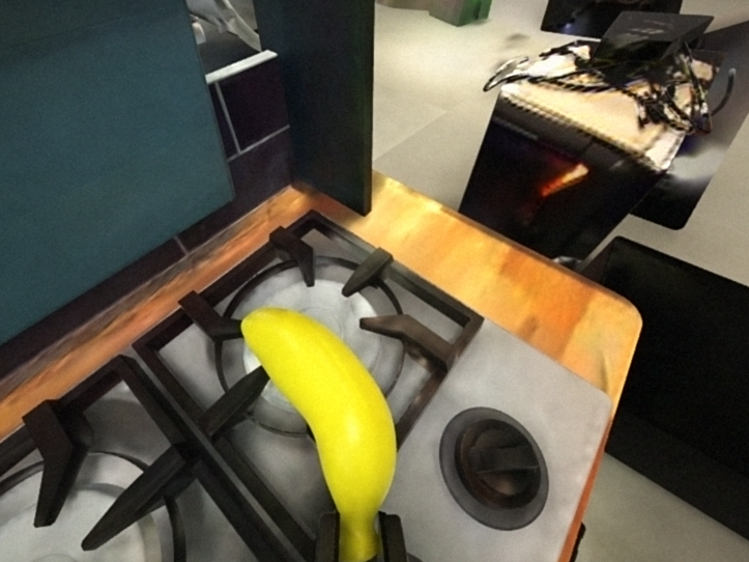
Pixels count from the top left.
From the hand's current position, the stove knob at column 489, row 457 is to the right.
Aligning the fingers with the stove knob at column 489, row 457, as seen in the wrist camera, takes a vertical move of 0.7 inches up.
Measured from the camera, the stove knob at column 489, row 457 is 5.0 inches away.
